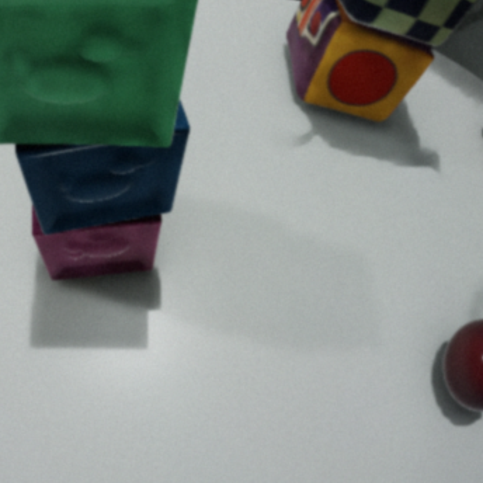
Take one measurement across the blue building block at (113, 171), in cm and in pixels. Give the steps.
Physical size: about 5.3 cm
Edge pixels: (29, 195), (183, 153)
Size in pixels = sqrt((183 - 29)^2 + (195 - 153)^2) = 160 px
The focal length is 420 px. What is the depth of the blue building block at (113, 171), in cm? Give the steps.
Distance = focal length * physical size / size in pixels = 420 * 5.3 / 160 = 13.9 cm
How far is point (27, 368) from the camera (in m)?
0.195
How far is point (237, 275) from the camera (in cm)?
22.6
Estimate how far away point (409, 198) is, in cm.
26.5
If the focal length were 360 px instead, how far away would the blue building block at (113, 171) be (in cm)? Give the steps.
Distance = focal length * physical size / size in pixels = 360 * 5.3 / 160 = 11.9 cm
